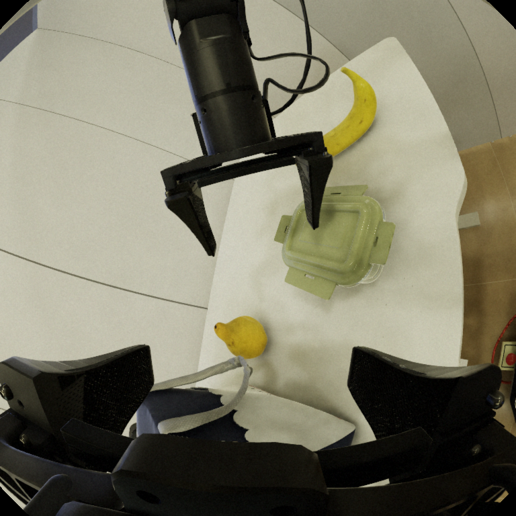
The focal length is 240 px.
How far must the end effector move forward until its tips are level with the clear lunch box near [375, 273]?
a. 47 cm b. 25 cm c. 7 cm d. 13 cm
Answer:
d.
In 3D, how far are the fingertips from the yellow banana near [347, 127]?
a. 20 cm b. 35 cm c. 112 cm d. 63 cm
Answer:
b.
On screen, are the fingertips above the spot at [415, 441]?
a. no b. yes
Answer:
b.
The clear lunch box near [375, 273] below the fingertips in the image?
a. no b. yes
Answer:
a.
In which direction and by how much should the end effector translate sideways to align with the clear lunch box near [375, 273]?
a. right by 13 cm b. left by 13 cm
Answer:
a.
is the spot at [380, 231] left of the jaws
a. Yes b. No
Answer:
b.
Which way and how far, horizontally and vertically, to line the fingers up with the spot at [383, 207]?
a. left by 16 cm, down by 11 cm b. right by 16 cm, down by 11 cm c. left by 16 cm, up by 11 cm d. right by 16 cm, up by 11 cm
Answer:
d.
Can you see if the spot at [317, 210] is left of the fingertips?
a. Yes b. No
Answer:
b.
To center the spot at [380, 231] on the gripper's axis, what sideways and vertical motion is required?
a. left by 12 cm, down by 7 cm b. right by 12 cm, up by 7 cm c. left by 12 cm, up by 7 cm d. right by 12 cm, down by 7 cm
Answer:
b.
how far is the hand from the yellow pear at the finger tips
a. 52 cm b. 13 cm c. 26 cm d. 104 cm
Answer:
c.
